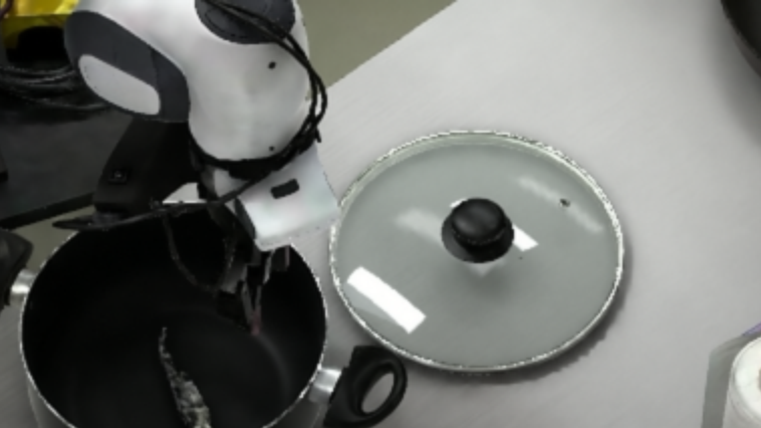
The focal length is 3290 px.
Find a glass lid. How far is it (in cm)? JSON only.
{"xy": [543, 272], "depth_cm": 269.9}
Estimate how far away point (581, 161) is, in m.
2.798
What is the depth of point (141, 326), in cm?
270.5
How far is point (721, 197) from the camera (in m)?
2.775
